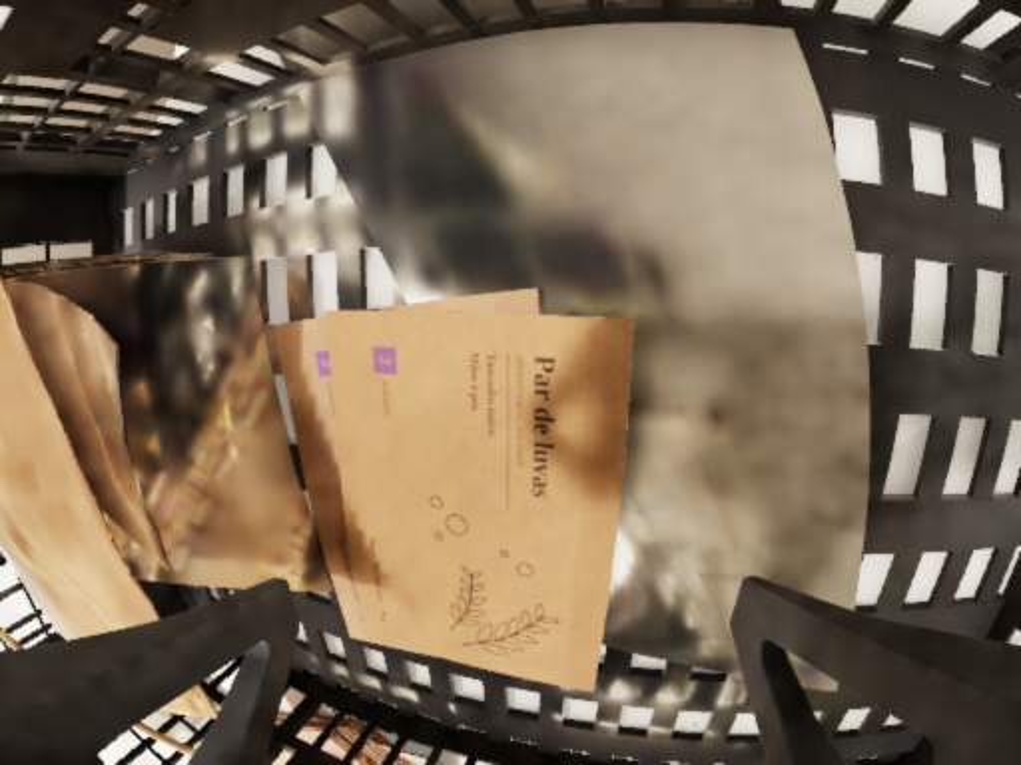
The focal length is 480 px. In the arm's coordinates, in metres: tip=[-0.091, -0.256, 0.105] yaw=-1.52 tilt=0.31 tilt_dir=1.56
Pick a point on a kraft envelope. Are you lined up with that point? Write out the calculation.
Kraft envelope: at (429, 453)
Going straight down, the gripper lands at: (587, 462)
Offset right in the image ≈ -0.063 m
Offset up in the image ≈ -0.005 m
Image right, in the arm's axes = (cos(yaw), sin(yaw)) = (cos(-1.52), sin(-1.52)) = (0.051, -0.999)
Image up, in the arm's axes = (-sin(yaw), cos(yaw)) = (0.999, 0.051)
Move = offset right * image right + offset up * image up = -0.063 * (0.051, -0.999) + (-0.005) * (0.999, 0.051) = (-0.008, 0.063) m
New position = tip + move = (-0.091, -0.256) + (-0.008, 0.063) = (-0.099, -0.193) m
Length of the move = sqrt((-0.008)^2 + 0.063^2) = 0.064 m
Lined up (within 0.02 m)? 0.064 >= 0.02, so no
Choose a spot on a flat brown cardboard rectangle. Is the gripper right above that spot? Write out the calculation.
Flat brown cardboard rectangle: at (318, 419)
Going straight down, the gripper lands at: (587, 462)
Offset right in the image ≈ -0.123 m
Offset up in the image ≈ 0.001 m
Image right, in the arm's axes = (cos(yaw), sin(yaw)) = (cos(-1.52), sin(-1.52)) = (0.051, -0.999)
Image up, in the arm's axes = (-sin(yaw), cos(yaw)) = (0.999, 0.051)
Move = offset right * image right + offset up * image up = -0.123 * (0.051, -0.999) + 0.001 * (0.999, 0.051) = (-0.005, 0.123) m
New position = tip + move = (-0.091, -0.256) + (-0.005, 0.123) = (-0.096, -0.133) m
Length of the move = sqrt((-0.005)^2 + 0.123^2) = 0.123 m
Lined up (within 0.02 m)? 0.123 >= 0.02, so no
